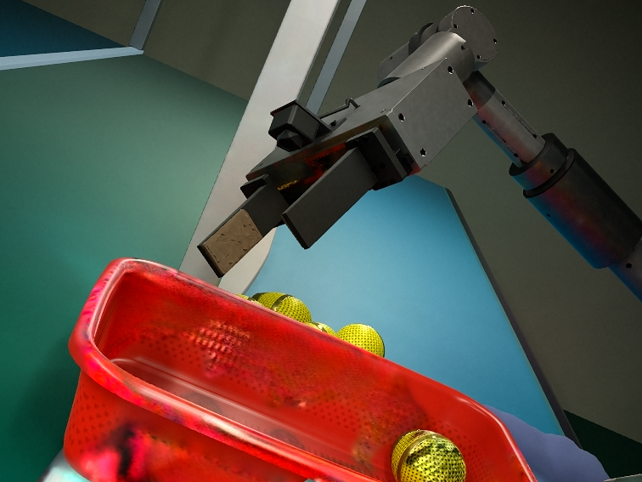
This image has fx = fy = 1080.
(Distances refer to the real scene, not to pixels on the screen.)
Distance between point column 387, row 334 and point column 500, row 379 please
15.4 cm

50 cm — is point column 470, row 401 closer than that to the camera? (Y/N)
N

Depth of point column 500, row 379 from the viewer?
132.9 cm

